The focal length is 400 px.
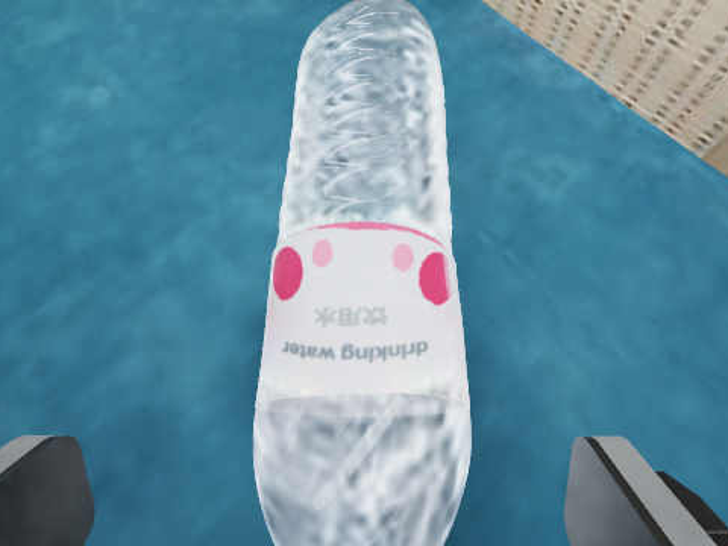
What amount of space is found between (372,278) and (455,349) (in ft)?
0.101

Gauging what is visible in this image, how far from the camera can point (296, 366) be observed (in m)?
0.100

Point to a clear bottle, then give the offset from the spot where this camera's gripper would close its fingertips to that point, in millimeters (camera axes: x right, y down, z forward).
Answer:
[370, 393], offset (8, -7, 15)

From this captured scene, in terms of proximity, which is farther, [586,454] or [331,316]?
[331,316]

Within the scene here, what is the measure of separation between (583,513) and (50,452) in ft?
0.282

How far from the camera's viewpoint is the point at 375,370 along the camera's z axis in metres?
0.094

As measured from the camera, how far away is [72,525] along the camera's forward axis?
2.83 inches

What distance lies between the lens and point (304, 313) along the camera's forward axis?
0.344ft

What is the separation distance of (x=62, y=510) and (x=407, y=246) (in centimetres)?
8.7

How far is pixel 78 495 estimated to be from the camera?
7.3 centimetres

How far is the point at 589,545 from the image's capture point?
6.0 cm

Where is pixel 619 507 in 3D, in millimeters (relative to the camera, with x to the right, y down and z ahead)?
(35, 32, 52)

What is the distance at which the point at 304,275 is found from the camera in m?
0.110

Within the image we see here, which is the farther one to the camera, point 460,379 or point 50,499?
point 460,379

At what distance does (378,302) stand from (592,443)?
0.056m

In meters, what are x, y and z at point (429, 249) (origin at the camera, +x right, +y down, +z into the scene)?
(0.019, -0.007, 0.114)

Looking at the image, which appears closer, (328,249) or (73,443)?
(73,443)

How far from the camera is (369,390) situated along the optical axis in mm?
93
